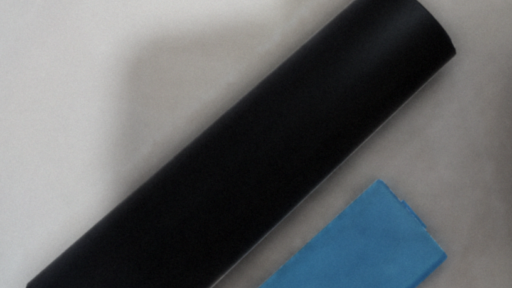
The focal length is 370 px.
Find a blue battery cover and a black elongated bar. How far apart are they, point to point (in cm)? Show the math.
Blue battery cover: pixel (347, 284), depth ≈ 11.9 cm
Black elongated bar: pixel (149, 285), depth ≈ 10.7 cm
Difference across the image ≈ 5.9 cm
Depth difference = 11.9 − 10.7 = 1.2 cm
Total distance = √(difference across the image² + depth difference²) = √(5.9² + 1.2²) = 6.0 cm
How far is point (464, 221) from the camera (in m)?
0.126
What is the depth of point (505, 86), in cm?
13.5
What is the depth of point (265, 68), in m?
0.135
